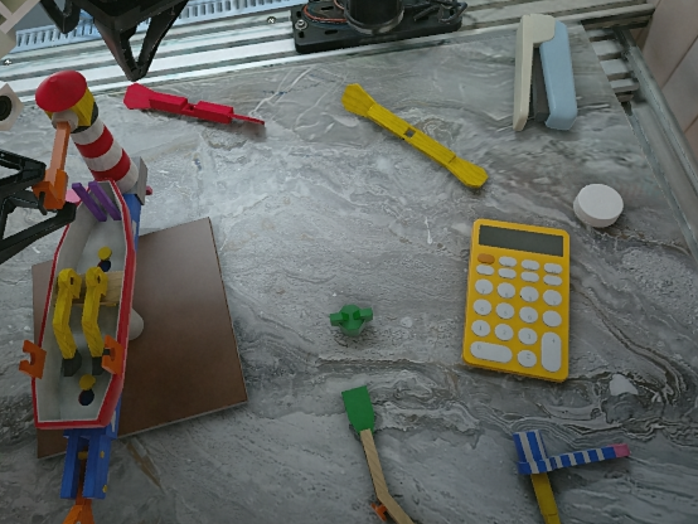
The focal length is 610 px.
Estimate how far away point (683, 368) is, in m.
0.507
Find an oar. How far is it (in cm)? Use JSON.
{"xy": [366, 416], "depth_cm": 51.2}
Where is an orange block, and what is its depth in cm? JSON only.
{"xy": [52, 195], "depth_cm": 42.5}
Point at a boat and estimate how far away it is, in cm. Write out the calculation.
Position in the image: (91, 335)
Opposite edges: (65, 428), (91, 181)
Apparent size = sqrt((91 - 65)^2 + (428 - 181)^2) = 248 px
Actual size ≈ 18.9 cm
Distance from the camera = focal length * actual size / apparent size = 610 * 18.9 / 248 = 46.5 cm
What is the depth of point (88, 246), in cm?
53.9
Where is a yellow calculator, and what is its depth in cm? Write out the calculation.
Position in the image: (534, 330)
Opposite edges: (514, 373), (525, 225)
Apparent size = sqrt((525 - 514)^2 + (373 - 225)^2) = 148 px
Actual size ≈ 13.9 cm
Distance from the camera = focal length * actual size / apparent size = 610 * 13.9 / 148 = 57.3 cm
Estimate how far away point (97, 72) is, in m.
0.772
